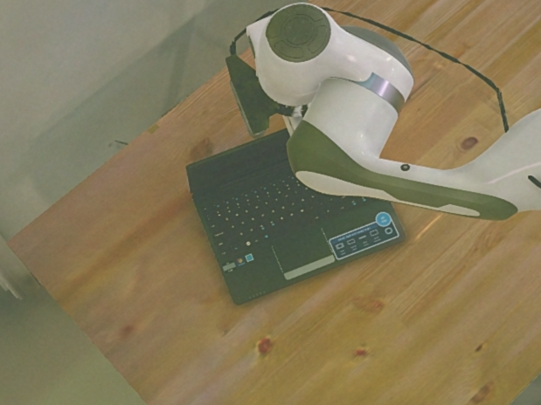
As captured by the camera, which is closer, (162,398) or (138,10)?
(162,398)

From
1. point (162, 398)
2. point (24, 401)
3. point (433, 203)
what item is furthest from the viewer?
point (24, 401)

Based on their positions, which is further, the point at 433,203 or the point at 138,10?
the point at 138,10

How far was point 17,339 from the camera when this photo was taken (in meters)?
2.26

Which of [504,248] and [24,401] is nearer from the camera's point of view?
[504,248]

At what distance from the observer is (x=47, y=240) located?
5.089 feet

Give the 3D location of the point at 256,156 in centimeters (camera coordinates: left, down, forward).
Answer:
(2.2, -7.1, 145.8)

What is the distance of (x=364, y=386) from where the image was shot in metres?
1.42

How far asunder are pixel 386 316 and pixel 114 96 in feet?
2.81

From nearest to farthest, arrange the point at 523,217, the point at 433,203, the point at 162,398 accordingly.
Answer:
the point at 433,203
the point at 162,398
the point at 523,217

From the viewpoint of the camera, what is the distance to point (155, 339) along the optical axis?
146.6cm

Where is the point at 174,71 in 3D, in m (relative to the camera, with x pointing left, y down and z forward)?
(0.215, -0.294, 2.120)

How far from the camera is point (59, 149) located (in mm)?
2008

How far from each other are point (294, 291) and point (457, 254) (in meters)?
0.26

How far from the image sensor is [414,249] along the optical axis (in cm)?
150.7

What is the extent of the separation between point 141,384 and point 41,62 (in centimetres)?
67.7

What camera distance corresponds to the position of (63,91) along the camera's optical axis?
1879 millimetres

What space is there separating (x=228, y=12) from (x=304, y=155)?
115.1cm

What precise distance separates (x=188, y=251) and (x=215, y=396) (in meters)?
0.24

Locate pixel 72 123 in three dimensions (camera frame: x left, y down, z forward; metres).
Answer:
(0.413, -0.165, 1.977)

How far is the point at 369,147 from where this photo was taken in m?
1.04

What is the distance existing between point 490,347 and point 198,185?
1.687ft

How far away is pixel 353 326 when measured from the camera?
1457 mm
